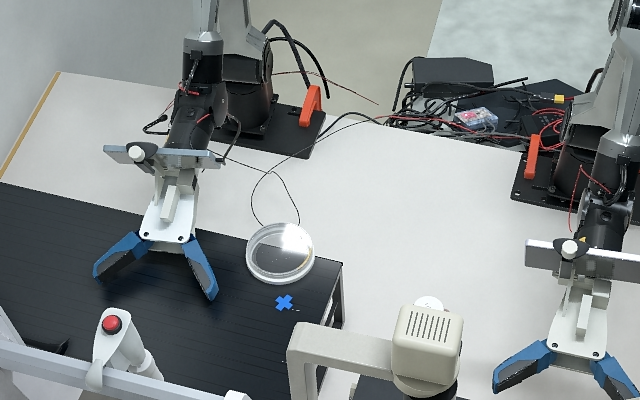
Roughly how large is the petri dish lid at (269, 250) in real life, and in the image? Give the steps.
Real size: about 9.0 cm
Endpoints: (246, 250), (313, 250)
Apparent size = 313 - 246 = 67 px
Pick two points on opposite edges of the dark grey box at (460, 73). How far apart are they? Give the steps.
Real size: about 14.6 cm
Endpoints: (413, 75), (492, 73)
Apparent size = sqrt((492 - 413)^2 + (75 - 73)^2) = 79 px
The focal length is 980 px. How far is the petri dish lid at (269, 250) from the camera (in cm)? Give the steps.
Distance = focal length * real size / apparent size = 980 * 9.0 / 67 = 131.6 cm
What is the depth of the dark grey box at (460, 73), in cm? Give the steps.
Distance = focal length * real size / apparent size = 980 * 14.6 / 79 = 181.1 cm
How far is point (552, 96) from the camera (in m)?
1.72
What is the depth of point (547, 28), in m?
1.93
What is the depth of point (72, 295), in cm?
130.6
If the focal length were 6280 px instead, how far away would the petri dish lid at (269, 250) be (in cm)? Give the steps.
Distance = focal length * real size / apparent size = 6280 * 9.0 / 67 = 843.6 cm
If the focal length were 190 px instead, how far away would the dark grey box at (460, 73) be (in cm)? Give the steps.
Distance = focal length * real size / apparent size = 190 * 14.6 / 79 = 35.1 cm
